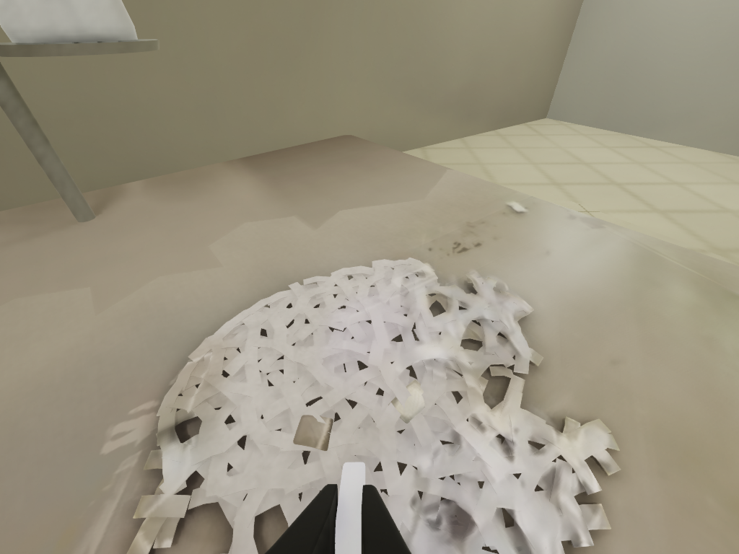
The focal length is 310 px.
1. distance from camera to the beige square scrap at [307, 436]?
11.5cm.
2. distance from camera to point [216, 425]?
12.2cm.
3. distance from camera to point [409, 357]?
14.0cm.
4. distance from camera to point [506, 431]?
12.0cm.
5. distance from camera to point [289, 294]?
17.8cm.
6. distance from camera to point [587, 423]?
12.6cm.
